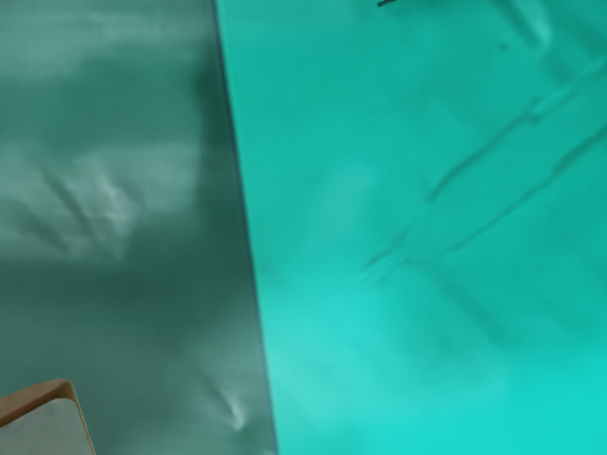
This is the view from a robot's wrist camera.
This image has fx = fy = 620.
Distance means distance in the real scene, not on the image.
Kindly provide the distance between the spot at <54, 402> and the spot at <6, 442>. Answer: ~1.1 cm
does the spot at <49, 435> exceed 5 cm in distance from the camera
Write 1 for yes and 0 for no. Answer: 1
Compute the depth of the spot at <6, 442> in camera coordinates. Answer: ~10.9 cm
